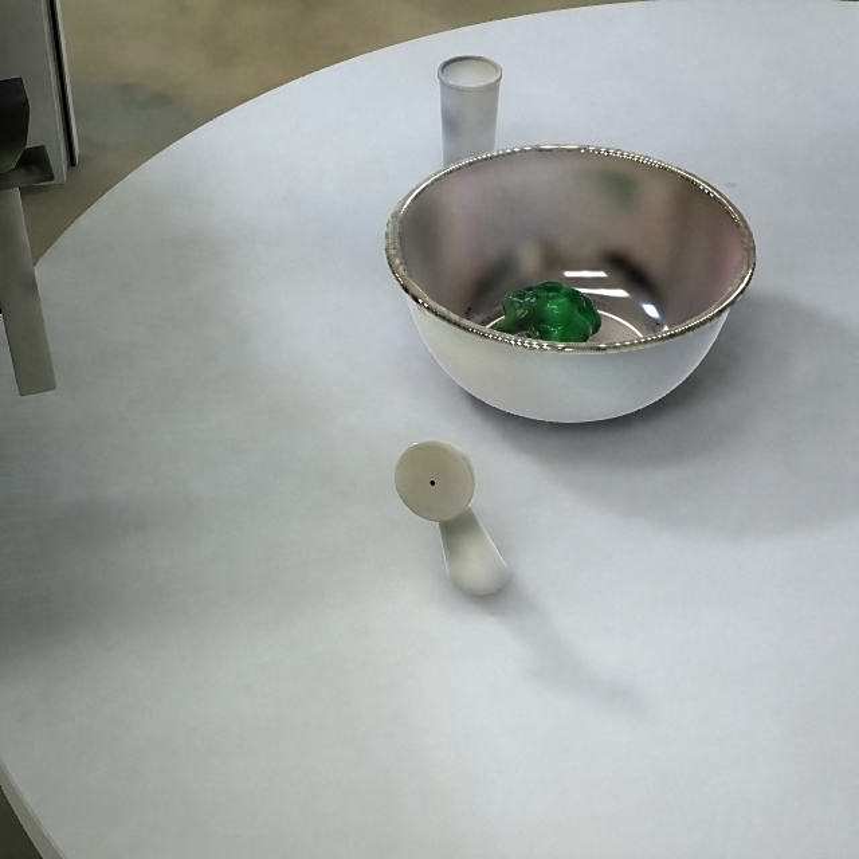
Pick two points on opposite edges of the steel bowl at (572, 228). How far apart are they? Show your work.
Actual size ≈ 17.0 cm
Edges: (397, 283), (750, 283)
Size in the image = 750 - 397 = 353 px
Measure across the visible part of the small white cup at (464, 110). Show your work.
Actual size ≈ 3.2 cm
Edges: (440, 112), (497, 109)
Size in the image = √((497 - 440)² + (112 - 109)²) = 57 px
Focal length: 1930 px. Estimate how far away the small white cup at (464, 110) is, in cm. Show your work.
Distance from the camera = focal length · actual size / size in the image = 1930 · 3.2 / 57 = 108.4 cm
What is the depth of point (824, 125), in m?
1.189
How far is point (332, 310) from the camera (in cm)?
103.5
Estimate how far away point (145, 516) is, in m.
0.906
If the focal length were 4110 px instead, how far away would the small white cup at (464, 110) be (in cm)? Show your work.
Distance from the camera = focal length · actual size / size in the image = 4110 · 3.2 / 57 = 230.7 cm
